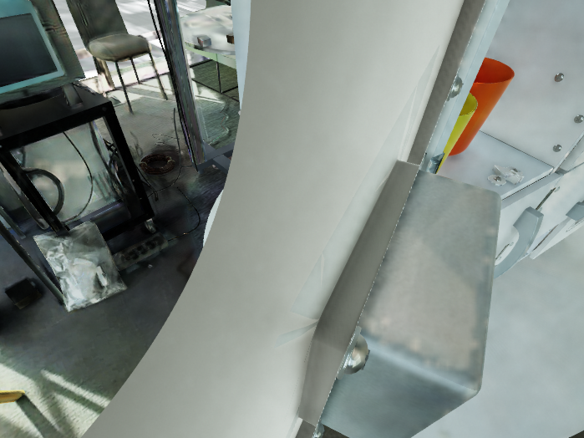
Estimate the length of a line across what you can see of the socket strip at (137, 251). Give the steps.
True span ≈ 28.3 cm
Opposite edges: (115, 263), (165, 238)
Span in the image = √((165 − 115)² + (263 − 238)²) = 56 px
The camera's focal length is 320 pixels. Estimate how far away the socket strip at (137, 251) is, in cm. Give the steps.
Distance = focal length × true span / span in the image = 320 × 28.3 / 56 = 161.7 cm
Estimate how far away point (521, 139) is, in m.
0.369
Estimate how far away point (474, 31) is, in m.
0.153
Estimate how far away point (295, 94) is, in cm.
2.1
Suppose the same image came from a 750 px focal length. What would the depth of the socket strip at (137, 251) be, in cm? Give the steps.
Distance = focal length × true span / span in the image = 750 × 28.3 / 56 = 379.0 cm
